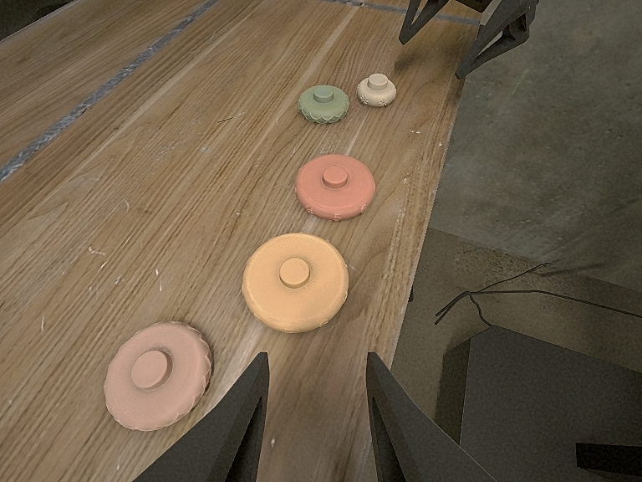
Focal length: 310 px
Tell me the distance from the viewpoint to point <351, 311>. Give it in metres.
0.265
Tell me the distance from the viewpoint to point <7, 251>. Give it in metres.
0.298
Tell me the distance from the viewpoint to point <68, 307>. Give it in metres.
0.268
